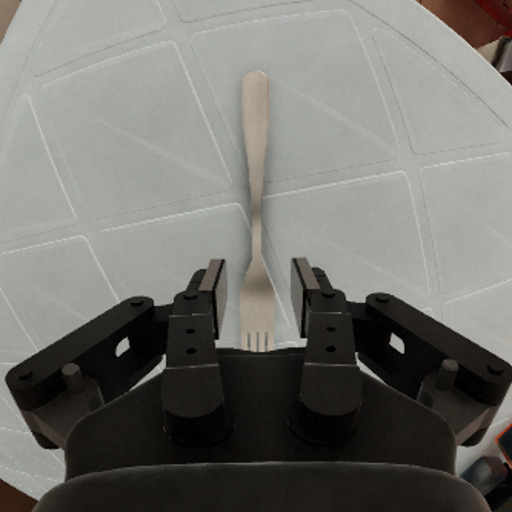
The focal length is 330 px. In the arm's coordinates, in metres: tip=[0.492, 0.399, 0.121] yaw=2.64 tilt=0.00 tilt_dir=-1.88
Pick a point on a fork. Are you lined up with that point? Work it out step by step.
Fork: pixel (252, 100)
Spot straight below the gripper: (258, 243)
Offset right in the picture ≈ -0.002 m
Offset up in the picture ≈ 0.088 m
Picture right, in the arm's axes = (cos(yaw), sin(yaw)) = (cos(2.64), sin(2.64)) = (-0.877, 0.481)
Picture up, in the arm's axes = (-sin(yaw), cos(yaw)) = (-0.481, -0.877)
Move = offset right × picture right + offset up × picture up = -0.002 × (-0.877, 0.481) + 0.088 × (-0.481, -0.877) = (-0.041, -0.078) m
New position = tip + move = (0.492, 0.399) + (-0.041, -0.078) = (0.451, 0.321) m
Distance to move = √((-0.041)² + (-0.078)²) = 0.088 m
Lined up (within 0.02 m)? 0.088 ≥ 0.02, so no
